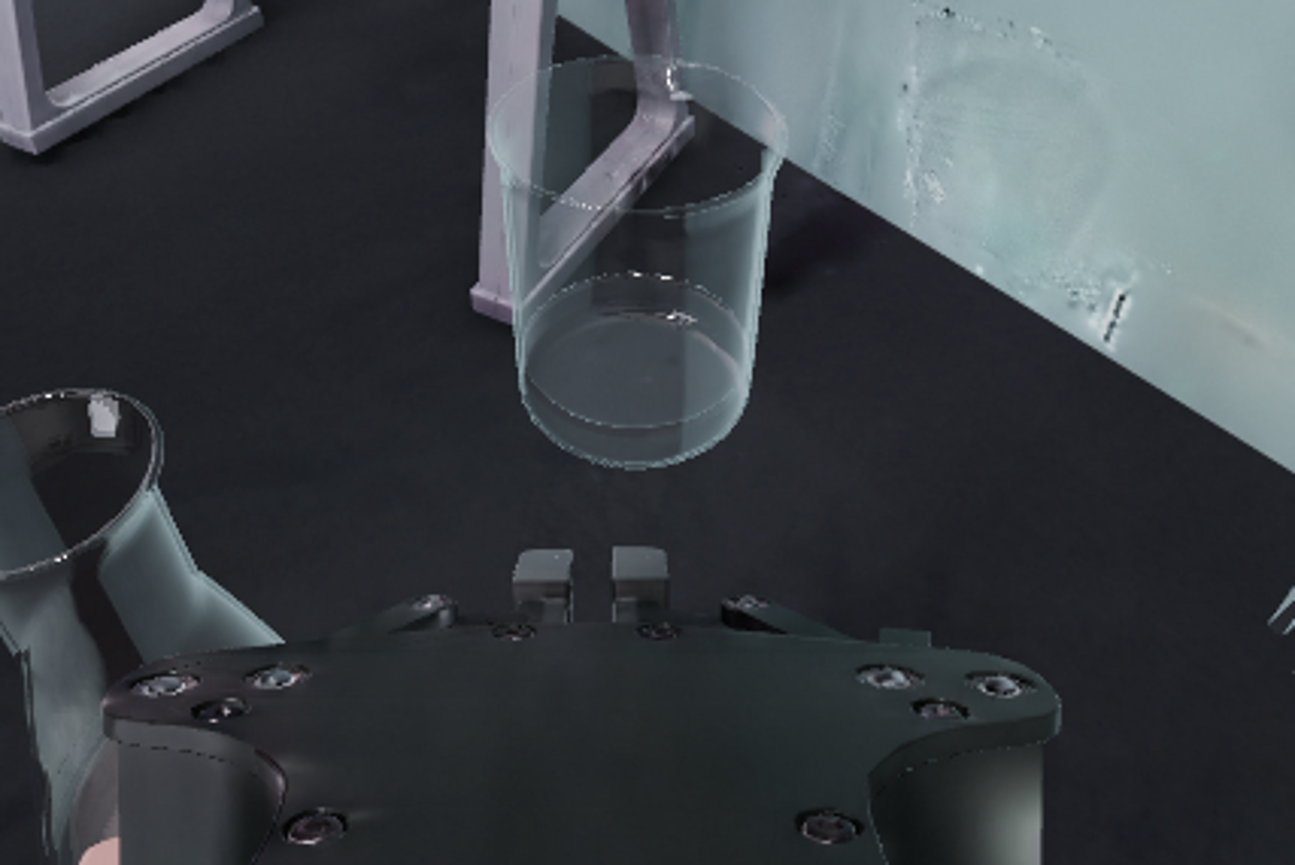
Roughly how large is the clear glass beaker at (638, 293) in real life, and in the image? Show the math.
Real size ~ 14.3 cm
Opposite edges: (638, 55), (638, 467)
Size in pixels = 467 - 55 = 412 px
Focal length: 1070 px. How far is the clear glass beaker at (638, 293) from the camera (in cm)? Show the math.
Depth = focal length * real size / size in pixels = 1070 * 14.3 / 412 = 37.1 cm
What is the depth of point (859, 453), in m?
0.390
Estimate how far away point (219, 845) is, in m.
0.092
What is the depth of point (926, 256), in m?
0.475
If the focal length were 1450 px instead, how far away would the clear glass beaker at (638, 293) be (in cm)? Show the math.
Depth = focal length * real size / size in pixels = 1450 * 14.3 / 412 = 50.3 cm
